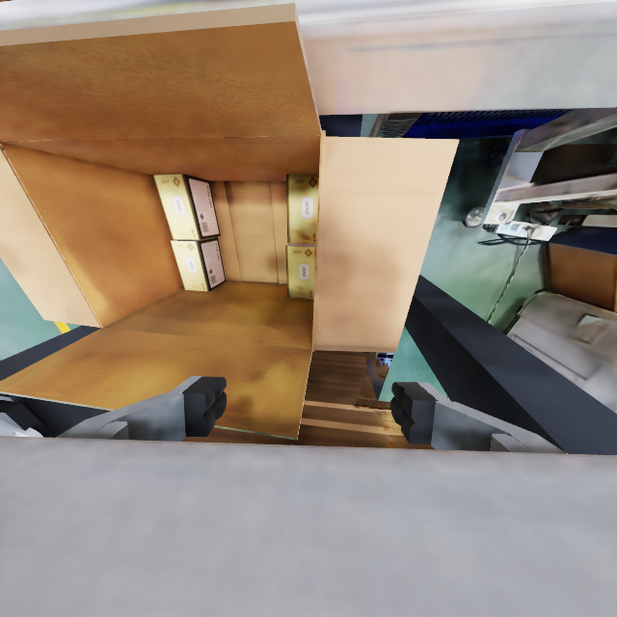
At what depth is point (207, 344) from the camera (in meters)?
0.277

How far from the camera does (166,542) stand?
2.3 cm

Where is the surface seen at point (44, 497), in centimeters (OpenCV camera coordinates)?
(-3.9, 2.8, 2.8)

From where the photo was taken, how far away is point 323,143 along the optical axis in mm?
166

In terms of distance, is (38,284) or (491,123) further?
(491,123)

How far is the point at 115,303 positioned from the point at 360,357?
2.875ft

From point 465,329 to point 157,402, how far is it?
650mm

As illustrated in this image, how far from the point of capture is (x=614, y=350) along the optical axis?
641 millimetres

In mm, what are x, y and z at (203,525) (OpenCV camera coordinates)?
(-14, 29, 25)

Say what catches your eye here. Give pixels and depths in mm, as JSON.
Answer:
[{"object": "brown cardboard box", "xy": [192, 113], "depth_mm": 128}, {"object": "pale yellow packet", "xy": [180, 212], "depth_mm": 383}, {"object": "white power strip", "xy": [519, 228], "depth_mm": 804}]

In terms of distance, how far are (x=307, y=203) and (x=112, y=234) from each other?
33.3 centimetres

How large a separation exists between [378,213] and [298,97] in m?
0.115

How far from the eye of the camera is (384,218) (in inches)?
7.52

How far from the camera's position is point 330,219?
0.632ft

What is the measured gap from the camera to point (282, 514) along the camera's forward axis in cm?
2.6

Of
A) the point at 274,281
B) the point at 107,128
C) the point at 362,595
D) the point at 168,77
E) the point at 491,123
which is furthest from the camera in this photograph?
the point at 491,123

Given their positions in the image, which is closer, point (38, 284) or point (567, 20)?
point (567, 20)

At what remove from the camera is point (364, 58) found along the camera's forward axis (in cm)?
10.2
